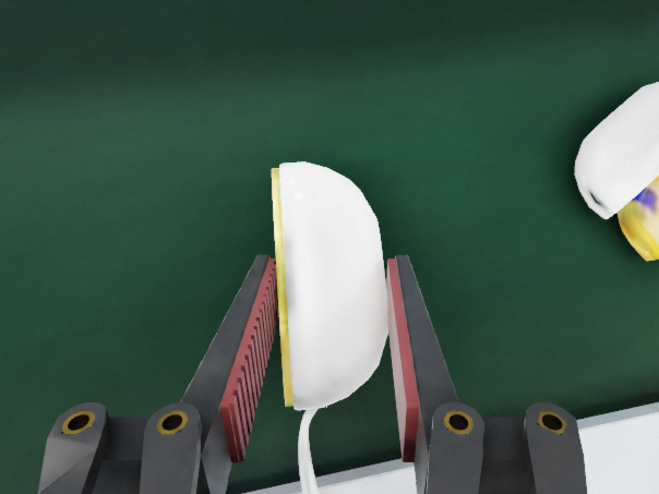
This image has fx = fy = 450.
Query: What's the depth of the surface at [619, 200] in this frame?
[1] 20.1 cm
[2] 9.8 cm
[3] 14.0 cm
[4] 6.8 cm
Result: [1]
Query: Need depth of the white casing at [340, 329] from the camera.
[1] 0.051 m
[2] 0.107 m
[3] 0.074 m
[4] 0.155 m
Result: [4]
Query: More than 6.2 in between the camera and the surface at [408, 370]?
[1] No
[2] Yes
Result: [1]
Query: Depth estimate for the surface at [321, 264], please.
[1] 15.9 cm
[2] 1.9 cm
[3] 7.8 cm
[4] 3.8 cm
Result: [1]
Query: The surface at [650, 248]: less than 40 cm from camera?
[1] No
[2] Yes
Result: [2]
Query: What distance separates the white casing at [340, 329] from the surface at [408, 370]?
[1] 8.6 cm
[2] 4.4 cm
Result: [2]
